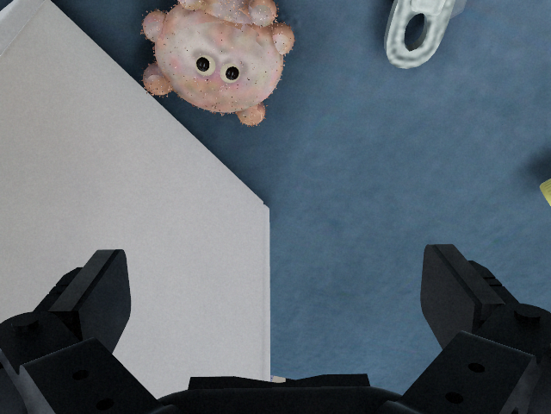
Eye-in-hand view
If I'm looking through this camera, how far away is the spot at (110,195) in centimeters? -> about 24.1cm
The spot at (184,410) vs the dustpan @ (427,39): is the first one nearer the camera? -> yes
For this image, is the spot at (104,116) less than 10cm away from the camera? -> no
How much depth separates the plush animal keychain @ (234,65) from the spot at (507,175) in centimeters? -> about 11.3cm
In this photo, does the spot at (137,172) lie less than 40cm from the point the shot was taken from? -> yes
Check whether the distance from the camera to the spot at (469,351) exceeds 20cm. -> no
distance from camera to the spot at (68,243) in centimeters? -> about 20.7cm
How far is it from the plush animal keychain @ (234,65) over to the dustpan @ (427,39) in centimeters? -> about 10.2cm
